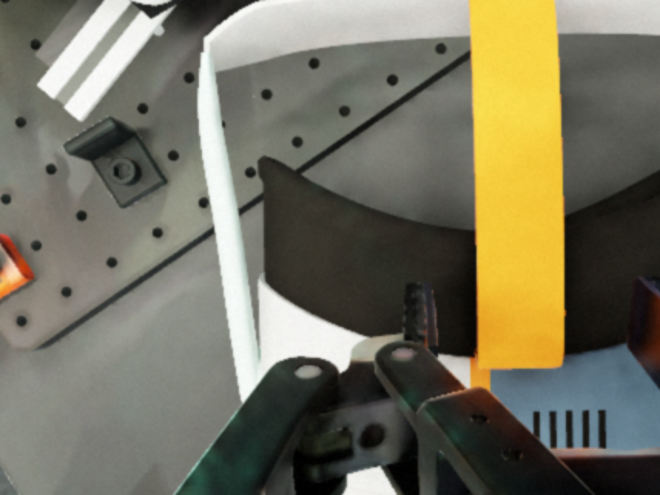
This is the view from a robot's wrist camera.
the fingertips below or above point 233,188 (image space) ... below
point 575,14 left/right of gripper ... right
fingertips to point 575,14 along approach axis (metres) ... 0.064
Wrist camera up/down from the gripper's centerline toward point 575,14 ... up
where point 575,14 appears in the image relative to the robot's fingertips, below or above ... above
